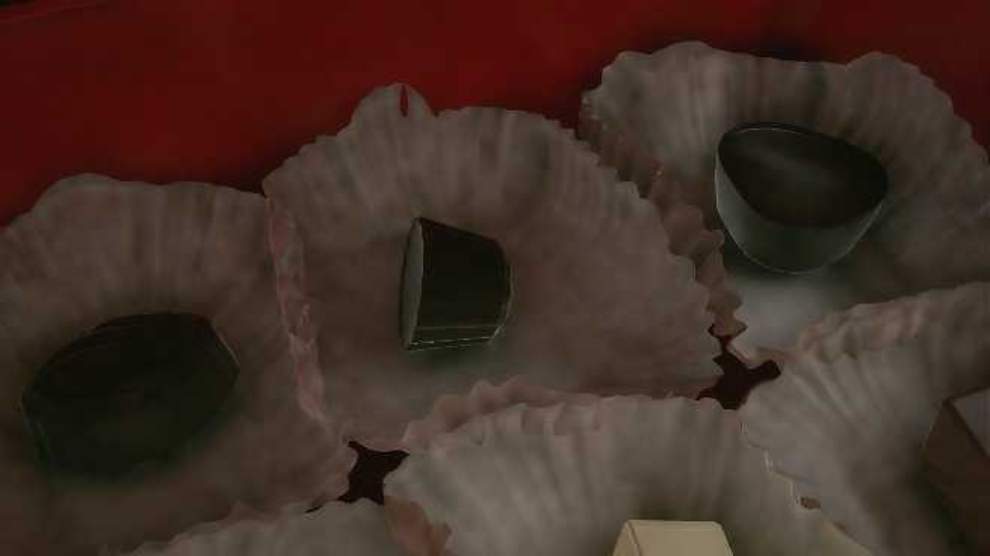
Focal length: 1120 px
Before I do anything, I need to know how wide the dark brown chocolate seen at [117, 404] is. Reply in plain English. Around 2.6 cm across.
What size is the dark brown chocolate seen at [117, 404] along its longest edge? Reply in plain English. It comes to about 3.7 cm.
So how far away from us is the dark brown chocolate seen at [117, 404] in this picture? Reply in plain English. Somewhere near 18.6 cm.
